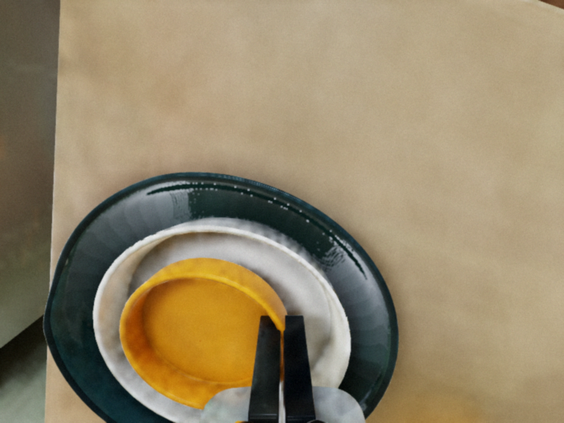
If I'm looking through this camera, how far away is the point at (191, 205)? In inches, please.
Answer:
Approximately 4.0 in.
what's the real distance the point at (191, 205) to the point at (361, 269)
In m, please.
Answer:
Approximately 0.062 m.
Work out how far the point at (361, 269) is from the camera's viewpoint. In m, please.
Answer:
Approximately 0.096 m.
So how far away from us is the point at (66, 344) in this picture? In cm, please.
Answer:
Approximately 11.2 cm.
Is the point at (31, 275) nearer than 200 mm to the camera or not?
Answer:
No.
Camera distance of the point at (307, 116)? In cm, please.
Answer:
Approximately 9.9 cm.
